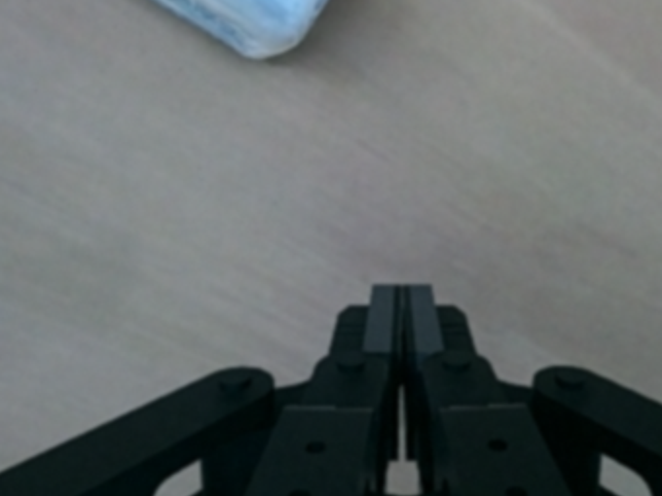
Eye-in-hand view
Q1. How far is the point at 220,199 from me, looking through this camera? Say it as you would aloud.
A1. three hundred forty-seven millimetres

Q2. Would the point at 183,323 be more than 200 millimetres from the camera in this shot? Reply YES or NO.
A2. YES

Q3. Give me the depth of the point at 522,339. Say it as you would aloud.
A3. four hundred millimetres

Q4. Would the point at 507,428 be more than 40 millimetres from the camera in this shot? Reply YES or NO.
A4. YES

